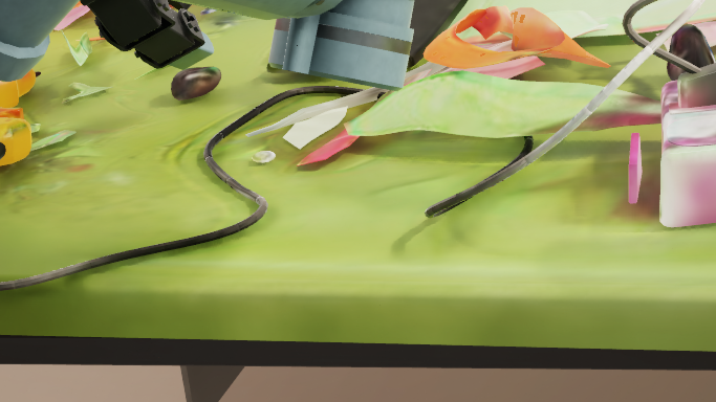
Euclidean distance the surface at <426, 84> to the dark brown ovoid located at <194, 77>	0.17 m.
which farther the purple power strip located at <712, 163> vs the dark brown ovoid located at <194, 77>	The dark brown ovoid.
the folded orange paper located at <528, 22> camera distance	1.27 m.
